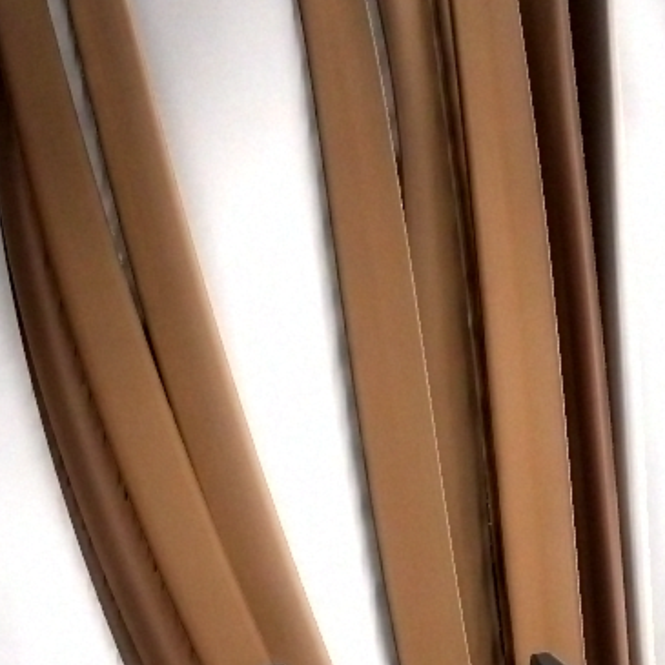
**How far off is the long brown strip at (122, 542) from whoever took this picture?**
17 cm

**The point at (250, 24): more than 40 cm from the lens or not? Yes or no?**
no

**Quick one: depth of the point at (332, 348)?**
17 cm

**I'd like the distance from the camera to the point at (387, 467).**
16 cm

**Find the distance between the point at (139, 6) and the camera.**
19 cm

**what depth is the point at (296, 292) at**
18 cm

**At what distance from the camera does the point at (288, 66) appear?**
18 cm

